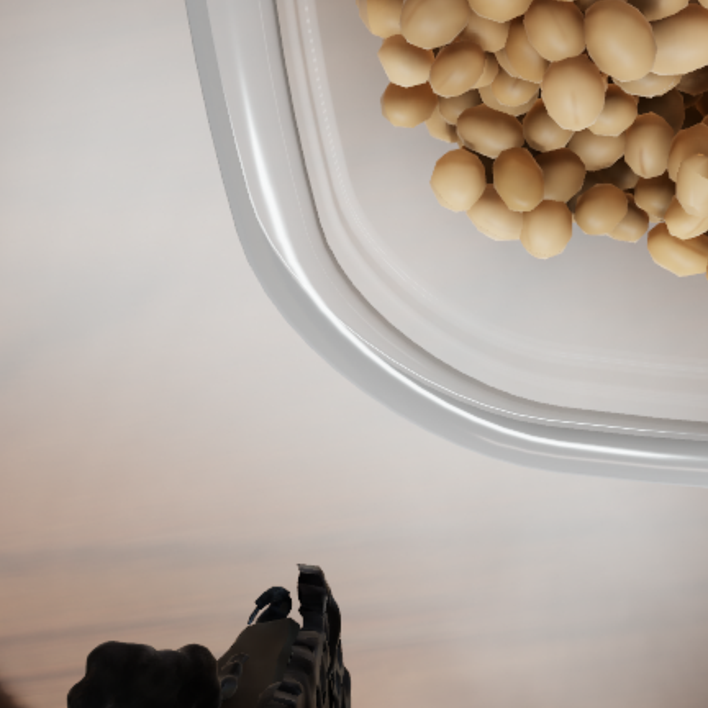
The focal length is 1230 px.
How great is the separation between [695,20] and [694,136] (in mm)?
16

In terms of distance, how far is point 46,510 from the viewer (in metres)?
0.25

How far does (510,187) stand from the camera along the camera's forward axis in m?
0.14

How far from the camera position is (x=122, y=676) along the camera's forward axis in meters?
0.07

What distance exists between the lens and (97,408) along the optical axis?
231mm

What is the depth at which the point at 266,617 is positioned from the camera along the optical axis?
97mm

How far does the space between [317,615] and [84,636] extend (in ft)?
0.60

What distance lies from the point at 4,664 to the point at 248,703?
207mm

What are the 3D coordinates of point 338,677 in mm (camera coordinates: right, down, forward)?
(-1, 26, 100)

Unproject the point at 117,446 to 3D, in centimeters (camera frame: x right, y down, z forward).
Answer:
(-4.4, 1.7, 23.5)

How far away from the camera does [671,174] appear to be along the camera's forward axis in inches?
5.67

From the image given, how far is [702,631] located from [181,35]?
6.12 inches

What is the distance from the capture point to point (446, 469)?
0.23 m

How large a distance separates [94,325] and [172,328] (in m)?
0.01

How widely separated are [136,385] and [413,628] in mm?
77

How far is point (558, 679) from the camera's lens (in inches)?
10.24

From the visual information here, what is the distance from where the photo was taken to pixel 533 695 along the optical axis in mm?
263

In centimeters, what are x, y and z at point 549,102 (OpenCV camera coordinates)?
(2.0, -2.6, 12.6)
